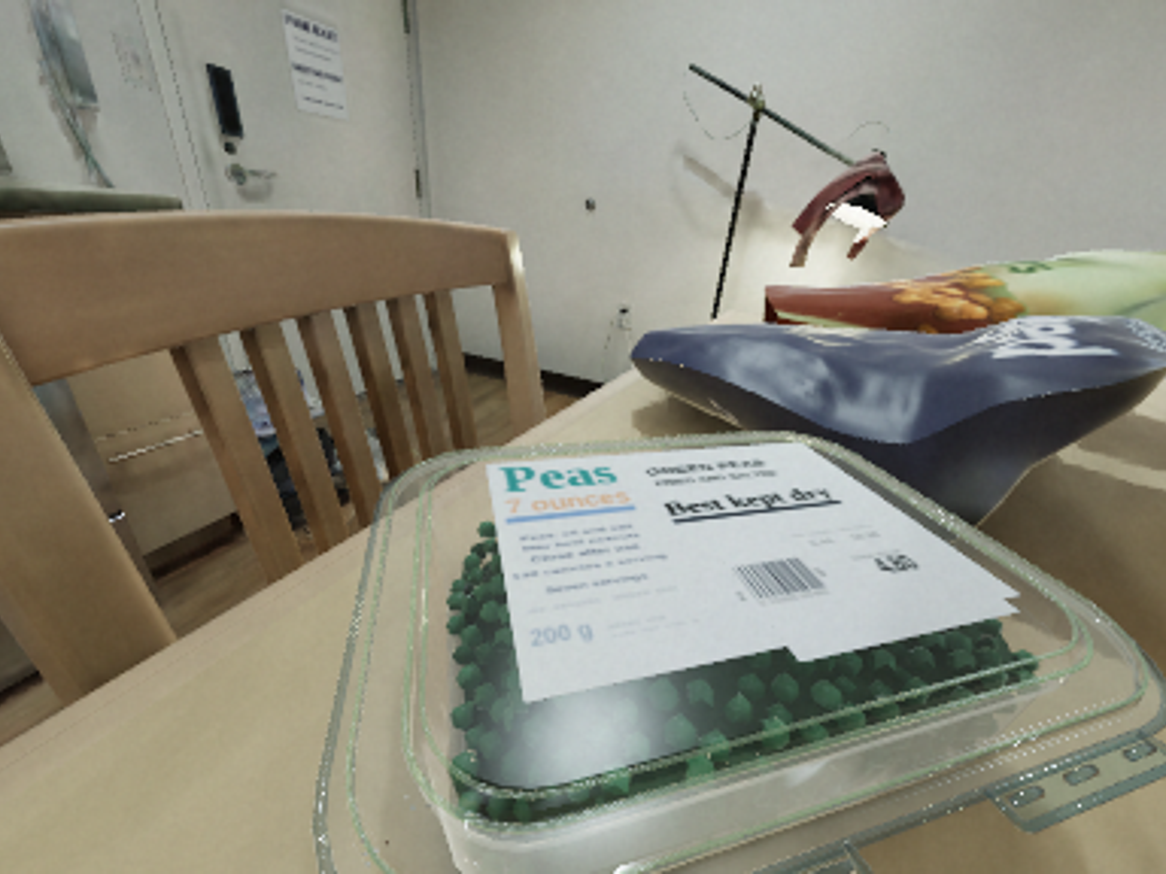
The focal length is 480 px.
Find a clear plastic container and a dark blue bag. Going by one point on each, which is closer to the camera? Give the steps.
Clear plastic container: pixel (532, 641), depth ≈ 9.8 cm
Dark blue bag: pixel (994, 383), depth ≈ 20.3 cm
Comparison: 9.8 < 20.3
Closer to the camera: clear plastic container
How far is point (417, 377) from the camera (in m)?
0.441
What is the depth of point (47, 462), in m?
0.182
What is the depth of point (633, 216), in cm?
202.7
